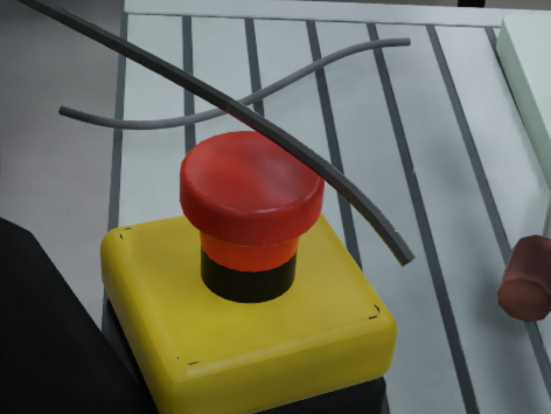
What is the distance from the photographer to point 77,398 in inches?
12.57

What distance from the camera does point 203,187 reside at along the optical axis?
0.305 m

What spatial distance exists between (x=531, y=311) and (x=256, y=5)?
0.242 m

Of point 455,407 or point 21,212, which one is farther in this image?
point 21,212

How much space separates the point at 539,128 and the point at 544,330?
0.112 metres

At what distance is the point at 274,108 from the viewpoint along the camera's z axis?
1.591 ft

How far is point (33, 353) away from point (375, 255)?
142 mm

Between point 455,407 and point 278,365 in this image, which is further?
point 455,407

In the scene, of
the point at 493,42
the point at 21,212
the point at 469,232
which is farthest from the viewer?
the point at 21,212

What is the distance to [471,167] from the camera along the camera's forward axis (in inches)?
18.21

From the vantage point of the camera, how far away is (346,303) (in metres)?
0.333

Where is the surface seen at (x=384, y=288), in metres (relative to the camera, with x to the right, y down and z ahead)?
(0.040, 0.030, 0.402)

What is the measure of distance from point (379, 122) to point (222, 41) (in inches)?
3.59

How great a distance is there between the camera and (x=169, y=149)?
1.497 feet

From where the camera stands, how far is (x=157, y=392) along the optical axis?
312mm

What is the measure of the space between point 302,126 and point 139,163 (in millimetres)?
74

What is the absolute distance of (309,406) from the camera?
336mm

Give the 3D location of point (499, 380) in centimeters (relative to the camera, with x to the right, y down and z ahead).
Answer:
(7.7, 5.9, 37.1)

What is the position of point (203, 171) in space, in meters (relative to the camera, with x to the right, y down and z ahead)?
(-0.020, -0.010, 0.310)

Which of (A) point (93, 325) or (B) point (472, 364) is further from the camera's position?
(B) point (472, 364)

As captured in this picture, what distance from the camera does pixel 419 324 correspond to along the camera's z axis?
0.389m

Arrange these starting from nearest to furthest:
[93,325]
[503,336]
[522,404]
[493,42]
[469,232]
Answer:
[93,325] → [522,404] → [503,336] → [469,232] → [493,42]
